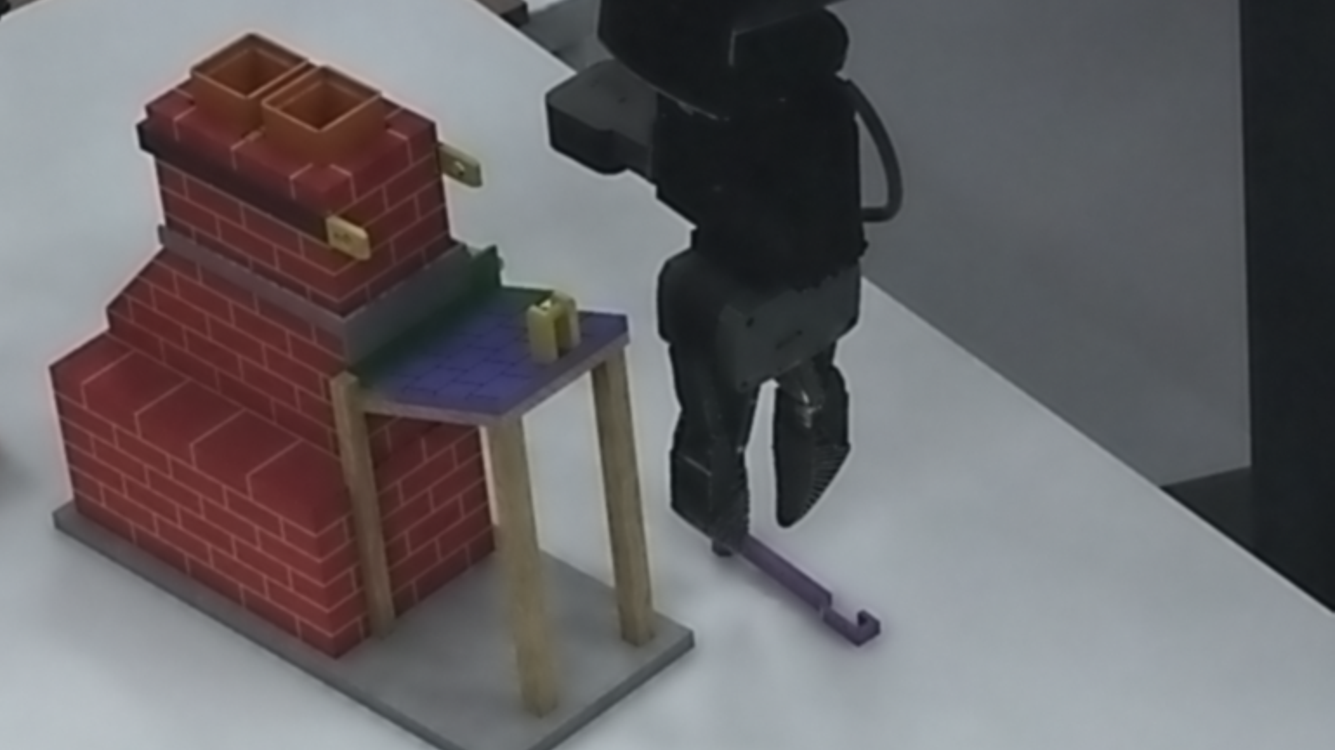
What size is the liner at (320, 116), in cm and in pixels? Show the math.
Real size: about 5.2 cm
Edges: (274, 145), (371, 86)
Apparent size = sqrt((371 - 274)^2 + (145 - 86)^2) = 114 px
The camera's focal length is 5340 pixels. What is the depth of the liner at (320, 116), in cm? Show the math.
Distance from the camera = focal length * real size / apparent size = 5340 * 5.2 / 114 = 243.6 cm
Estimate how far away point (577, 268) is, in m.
2.797
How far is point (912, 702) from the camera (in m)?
2.490
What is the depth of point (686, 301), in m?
2.440
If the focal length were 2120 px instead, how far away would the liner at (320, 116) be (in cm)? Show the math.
Distance from the camera = focal length * real size / apparent size = 2120 * 5.2 / 114 = 96.7 cm
